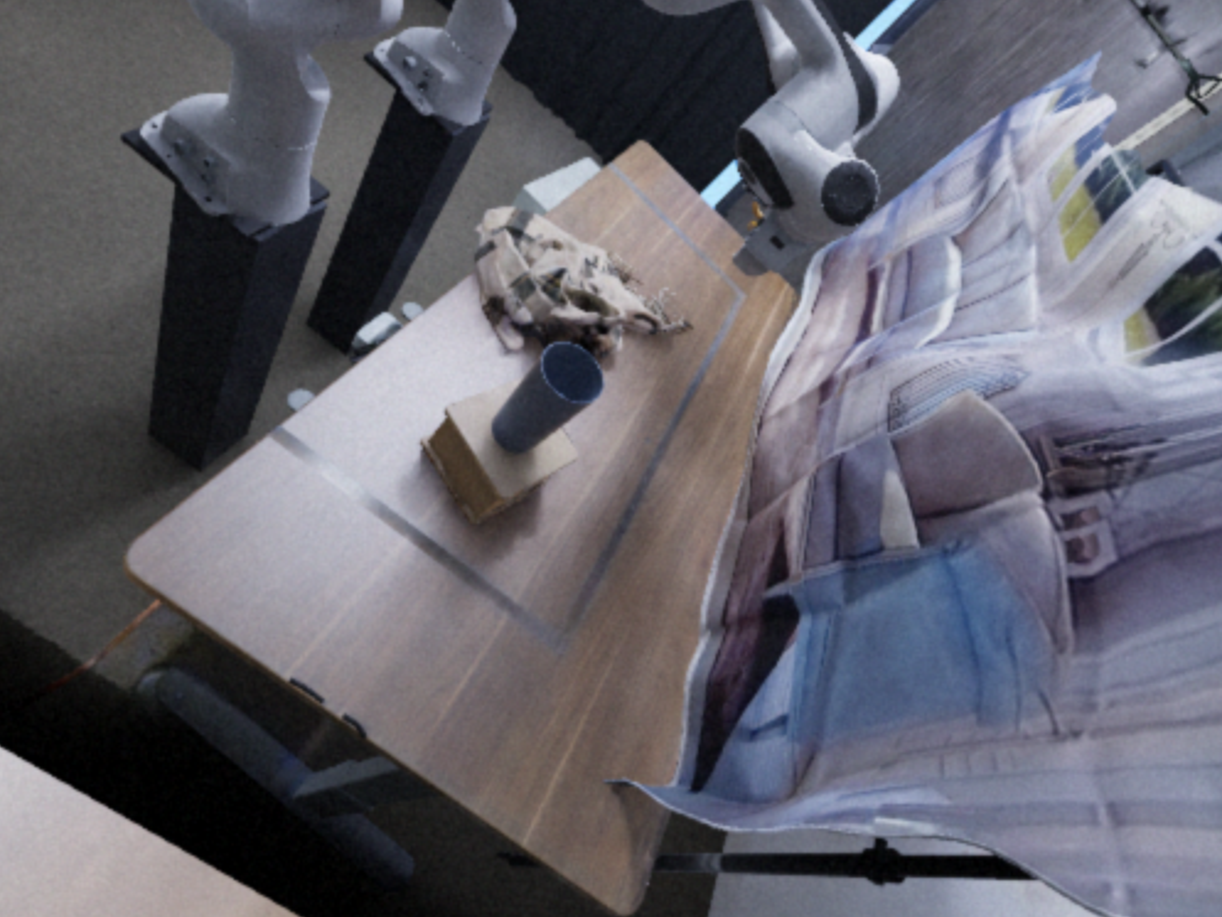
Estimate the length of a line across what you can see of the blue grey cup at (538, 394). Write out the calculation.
Physical size ~ 7.6 cm
Opposite edges: (522, 379), (566, 422)
Size in the image = sqrt((566 - 522)**2 + (422 - 379)**2) = 62 px
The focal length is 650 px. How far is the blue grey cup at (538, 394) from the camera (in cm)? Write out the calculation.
Depth = focal length * physical size / size in the image = 650 * 7.6 / 62 = 79.7 cm
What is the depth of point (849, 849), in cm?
157.2
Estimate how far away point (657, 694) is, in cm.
98.3
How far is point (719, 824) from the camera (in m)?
0.740
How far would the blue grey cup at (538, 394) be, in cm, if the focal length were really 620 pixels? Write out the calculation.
Depth = focal length * physical size / size in the image = 620 * 7.6 / 62 = 76.0 cm
